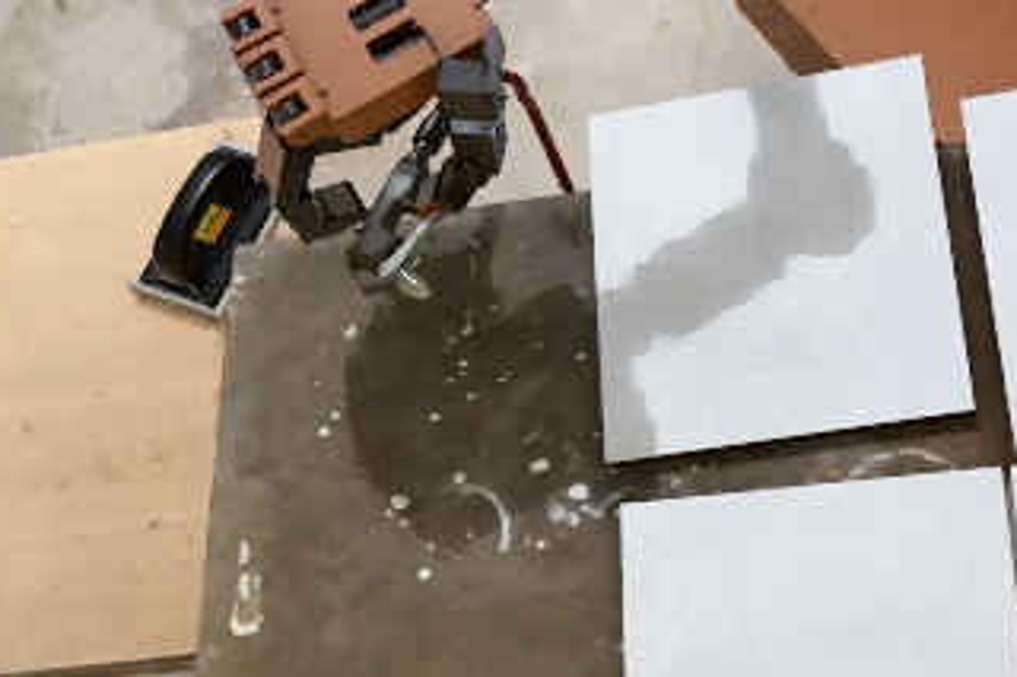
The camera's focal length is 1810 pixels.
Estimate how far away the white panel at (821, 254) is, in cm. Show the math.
Actual span ~ 25.2 cm
Endpoints: (598, 288), (949, 235)
Apparent span = sqrt((949 - 598)**2 + (288 - 235)**2) = 355 px
Depth = focal length * actual span / apparent span = 1810 * 25.2 / 355 = 128.5 cm
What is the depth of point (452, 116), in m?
1.184
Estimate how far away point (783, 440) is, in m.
1.229
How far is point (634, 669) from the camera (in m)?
1.183
